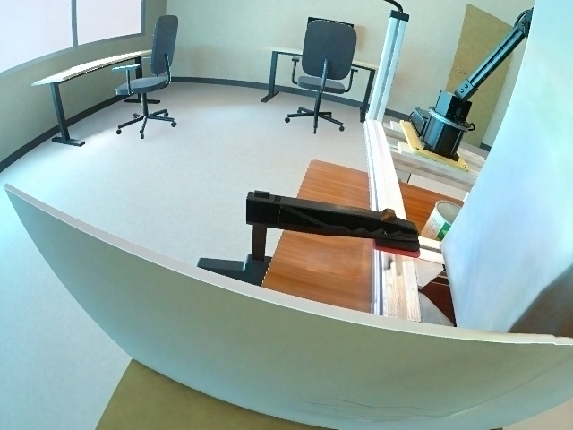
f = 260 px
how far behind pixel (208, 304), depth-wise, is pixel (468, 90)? Close to 28.8 cm.
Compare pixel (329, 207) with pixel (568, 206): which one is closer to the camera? Going with pixel (568, 206).
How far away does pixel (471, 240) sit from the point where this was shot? Its depth is about 21.0 cm.
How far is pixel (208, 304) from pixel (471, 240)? About 24.2 cm.
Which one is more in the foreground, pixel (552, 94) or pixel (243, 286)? Pixel (243, 286) is nearer.
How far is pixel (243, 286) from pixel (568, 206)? That's roughly 19.0 cm.
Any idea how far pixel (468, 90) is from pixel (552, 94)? Approximately 35.4 cm.
